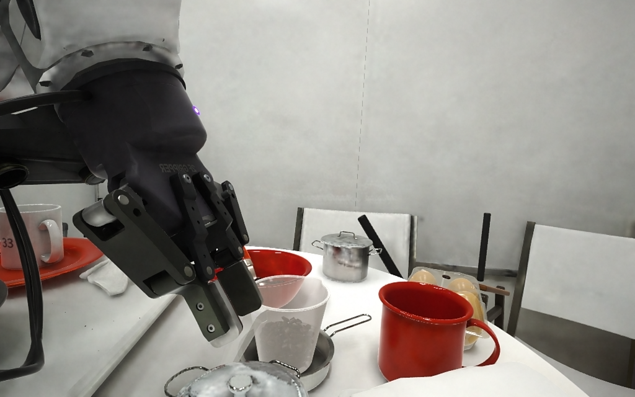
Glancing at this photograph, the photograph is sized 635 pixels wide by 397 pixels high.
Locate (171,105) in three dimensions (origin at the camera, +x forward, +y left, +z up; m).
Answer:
(0.184, 0.089, 0.056)

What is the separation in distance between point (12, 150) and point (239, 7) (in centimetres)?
127.7

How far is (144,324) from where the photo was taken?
326 mm

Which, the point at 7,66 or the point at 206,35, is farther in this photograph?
the point at 206,35

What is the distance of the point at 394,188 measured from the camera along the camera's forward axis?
3.946ft

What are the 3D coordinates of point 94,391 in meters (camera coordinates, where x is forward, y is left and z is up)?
(0.264, 0.194, -0.167)

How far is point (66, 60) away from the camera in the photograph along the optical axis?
0.162 metres

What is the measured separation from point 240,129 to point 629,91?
4.652 ft

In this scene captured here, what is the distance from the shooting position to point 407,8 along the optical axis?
1127 mm

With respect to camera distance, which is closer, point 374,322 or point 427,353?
point 427,353

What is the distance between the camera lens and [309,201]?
1.259 meters

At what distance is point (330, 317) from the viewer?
424 millimetres

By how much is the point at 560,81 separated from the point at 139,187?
1.385 meters

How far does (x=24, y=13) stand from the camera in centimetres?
14.5

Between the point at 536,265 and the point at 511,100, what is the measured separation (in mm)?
594

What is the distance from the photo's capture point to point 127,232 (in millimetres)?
146

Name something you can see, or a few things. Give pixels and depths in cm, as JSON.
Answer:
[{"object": "steel cooking pot", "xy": [336, 258], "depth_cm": 54.9}, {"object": "flat lid", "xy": [360, 242], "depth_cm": 55.7}, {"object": "red mug", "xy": [409, 316], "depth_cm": 27.2}]
